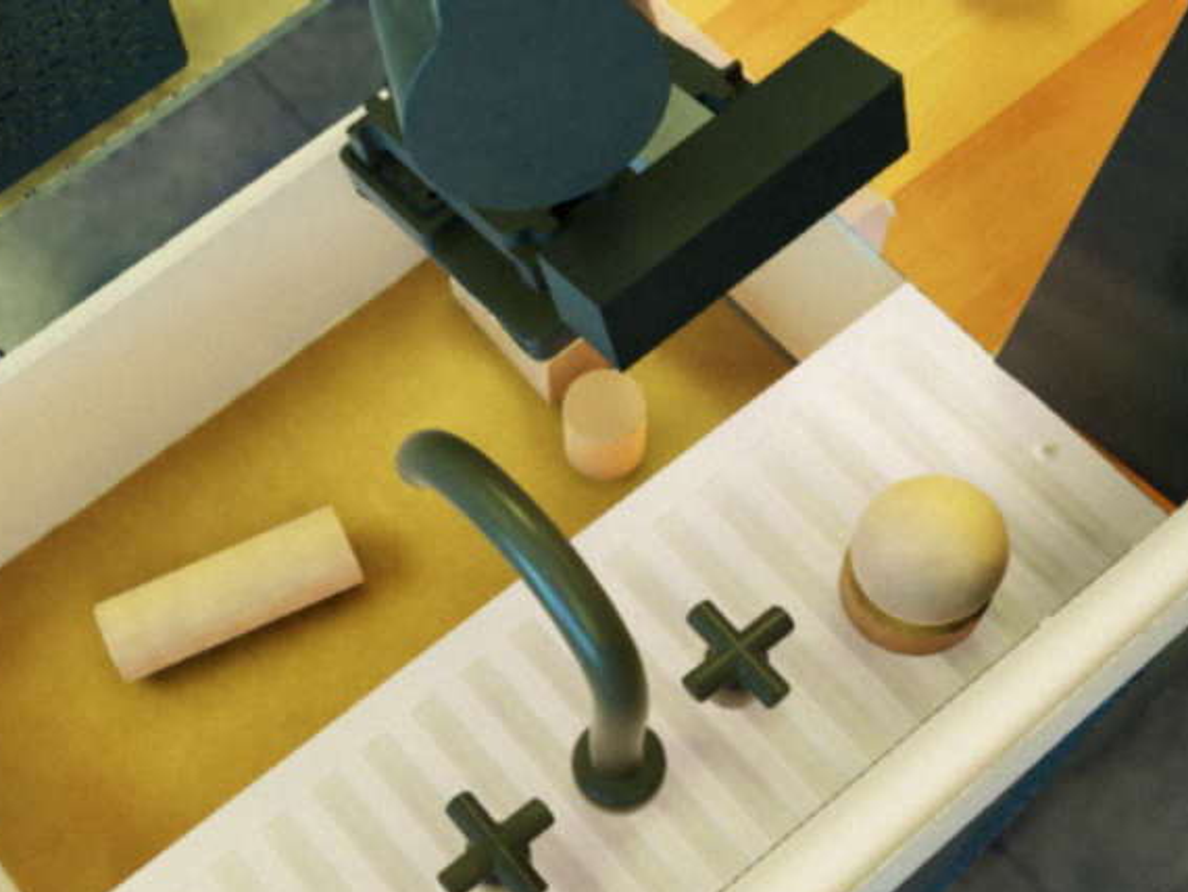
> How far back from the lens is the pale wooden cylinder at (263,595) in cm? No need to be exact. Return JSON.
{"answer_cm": 57}
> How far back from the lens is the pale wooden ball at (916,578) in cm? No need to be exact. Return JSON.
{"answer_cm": 43}
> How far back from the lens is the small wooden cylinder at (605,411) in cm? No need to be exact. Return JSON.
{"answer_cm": 57}
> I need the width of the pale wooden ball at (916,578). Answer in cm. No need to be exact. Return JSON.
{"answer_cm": 4}
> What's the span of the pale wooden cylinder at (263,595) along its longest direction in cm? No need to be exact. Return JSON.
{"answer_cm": 9}
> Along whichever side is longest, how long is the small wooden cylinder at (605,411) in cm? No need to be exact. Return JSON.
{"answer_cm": 4}
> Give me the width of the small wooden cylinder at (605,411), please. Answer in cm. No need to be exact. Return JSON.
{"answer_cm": 3}
